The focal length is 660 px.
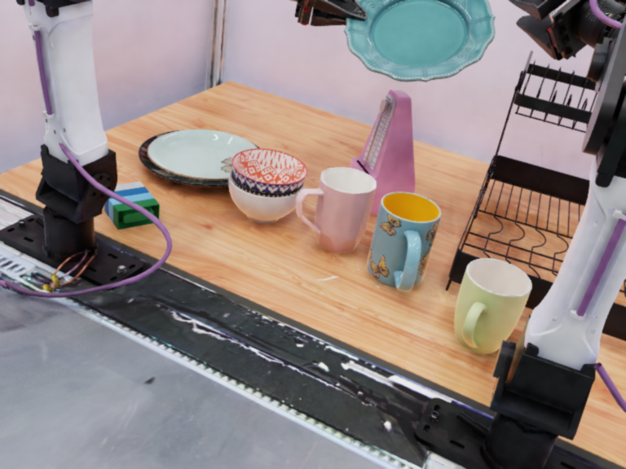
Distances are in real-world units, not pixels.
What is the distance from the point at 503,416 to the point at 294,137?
32.38 inches

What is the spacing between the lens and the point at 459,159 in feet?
4.49

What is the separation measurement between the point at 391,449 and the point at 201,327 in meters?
0.27

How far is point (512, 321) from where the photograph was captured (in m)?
0.80

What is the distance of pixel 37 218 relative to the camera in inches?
35.56

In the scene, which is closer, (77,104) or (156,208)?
(77,104)

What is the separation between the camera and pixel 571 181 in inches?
47.30

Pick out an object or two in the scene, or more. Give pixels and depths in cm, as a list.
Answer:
- plate (193, 148): 119.5 cm
- white bowl (248, 202): 98.5 cm
- blue mug (397, 234): 88.6 cm
- black dish rack (573, 193): 121.1 cm

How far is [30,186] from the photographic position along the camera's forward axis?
40.59 inches

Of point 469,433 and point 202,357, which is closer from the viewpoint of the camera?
point 469,433

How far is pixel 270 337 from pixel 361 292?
0.558 ft

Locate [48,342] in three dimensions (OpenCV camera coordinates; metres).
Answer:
(-0.299, 0.122, 0.743)

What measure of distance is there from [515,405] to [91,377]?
0.44 metres

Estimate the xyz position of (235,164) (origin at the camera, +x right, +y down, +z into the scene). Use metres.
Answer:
(-0.120, -0.108, 1.015)

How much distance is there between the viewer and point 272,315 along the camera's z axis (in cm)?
86.0

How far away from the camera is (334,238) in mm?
965

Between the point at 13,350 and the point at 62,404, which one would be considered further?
the point at 13,350

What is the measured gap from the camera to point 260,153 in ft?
3.47
